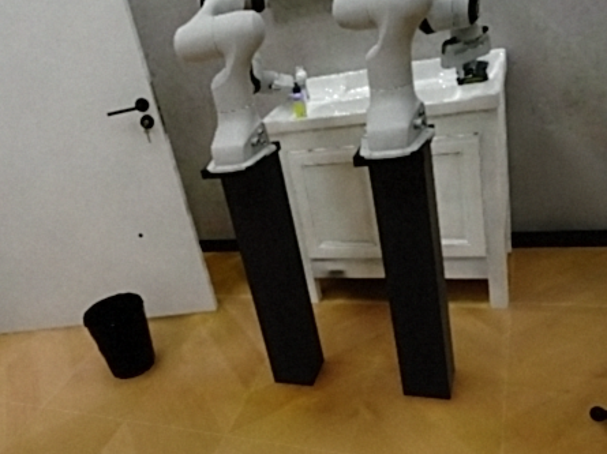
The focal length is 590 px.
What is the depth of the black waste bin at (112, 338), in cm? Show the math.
True span ~ 33.9 cm
Edge pixels: (105, 297), (143, 373)
Span in the image = sqrt((143 - 105)**2 + (373 - 297)**2) = 85 px
Depth = focal length * true span / span in the image = 590 * 33.9 / 85 = 235.3 cm
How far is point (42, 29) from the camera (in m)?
2.15
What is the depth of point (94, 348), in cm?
255.7
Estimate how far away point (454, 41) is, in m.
1.91
